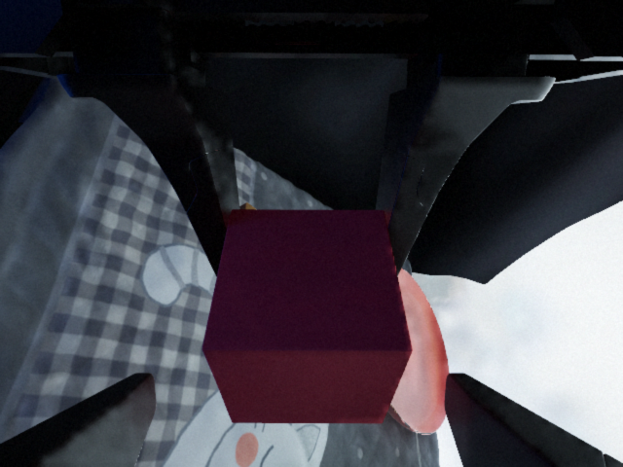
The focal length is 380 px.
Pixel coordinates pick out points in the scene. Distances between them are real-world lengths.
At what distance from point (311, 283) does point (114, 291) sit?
180mm

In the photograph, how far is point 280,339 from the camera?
90 millimetres

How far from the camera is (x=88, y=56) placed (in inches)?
3.67

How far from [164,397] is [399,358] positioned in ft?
0.641

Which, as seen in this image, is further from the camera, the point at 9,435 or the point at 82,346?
the point at 82,346

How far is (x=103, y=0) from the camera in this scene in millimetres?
87

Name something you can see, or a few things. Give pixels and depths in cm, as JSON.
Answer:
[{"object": "red cube", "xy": [274, 356], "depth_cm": 9.1}]

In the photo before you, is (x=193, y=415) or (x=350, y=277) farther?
(x=193, y=415)

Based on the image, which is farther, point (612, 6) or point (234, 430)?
point (234, 430)

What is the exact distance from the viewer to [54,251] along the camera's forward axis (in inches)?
8.57

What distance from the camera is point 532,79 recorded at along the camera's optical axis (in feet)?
0.282

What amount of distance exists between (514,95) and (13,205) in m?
0.247

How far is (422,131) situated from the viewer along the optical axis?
0.100 metres

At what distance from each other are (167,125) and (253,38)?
35 mm

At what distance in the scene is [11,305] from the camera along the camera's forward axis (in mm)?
192

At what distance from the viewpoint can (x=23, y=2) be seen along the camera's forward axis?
81 millimetres

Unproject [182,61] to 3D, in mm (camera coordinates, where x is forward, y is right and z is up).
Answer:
(105, -36, 48)

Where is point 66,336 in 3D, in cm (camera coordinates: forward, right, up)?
(20.6, -13.4, -5.6)
